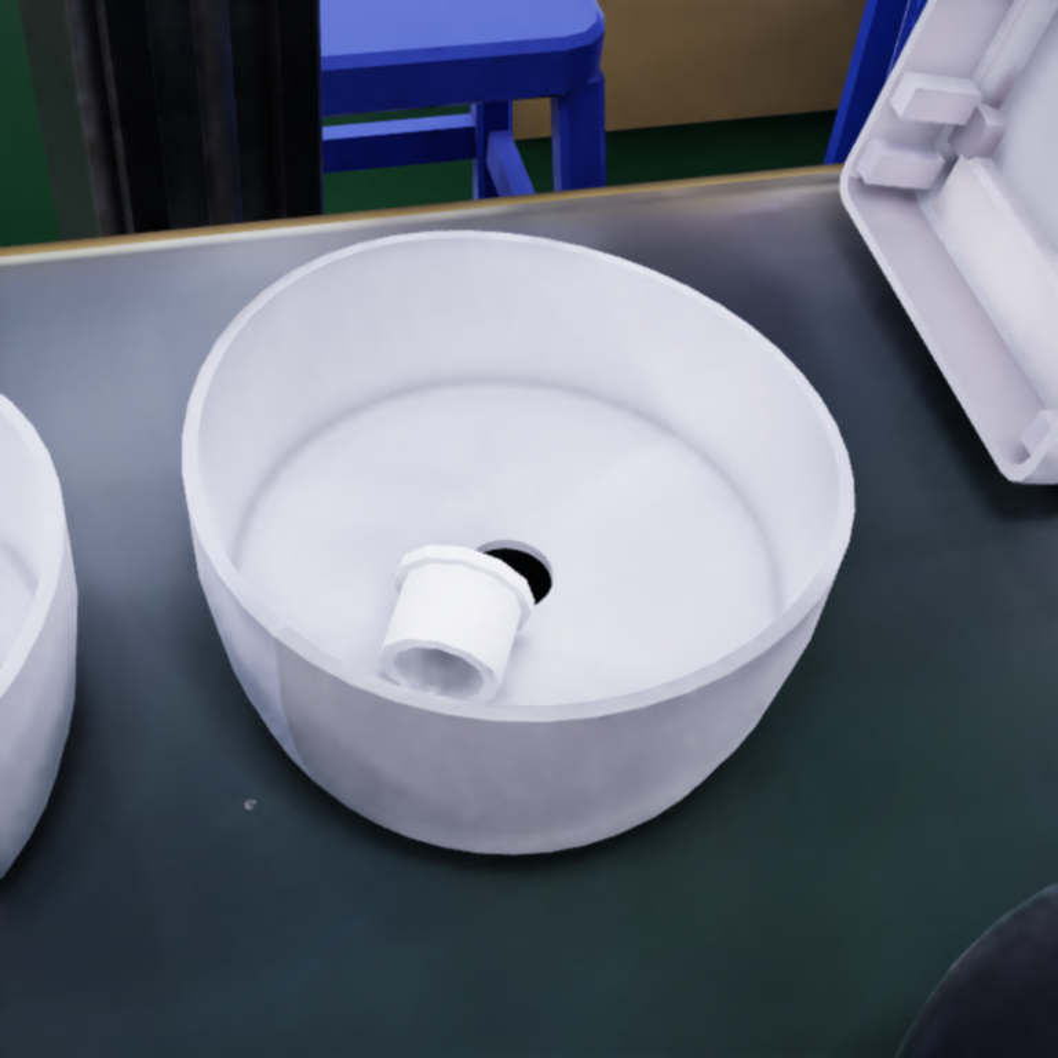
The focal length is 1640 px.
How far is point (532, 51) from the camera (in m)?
1.037
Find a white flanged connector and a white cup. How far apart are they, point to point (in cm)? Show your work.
White flanged connector: at (459, 623), depth ≈ 26.2 cm
White cup: at (608, 486), depth ≈ 31.1 cm
Difference across the image ≈ 3.5 cm
Depth difference = 31.1 − 26.2 = 4.9 cm
Straight-line distance = √(difference across the image² + depth difference²) = √(3.5² + 4.9²) = 6.0 cm
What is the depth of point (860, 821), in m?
0.290
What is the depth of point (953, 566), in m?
0.330
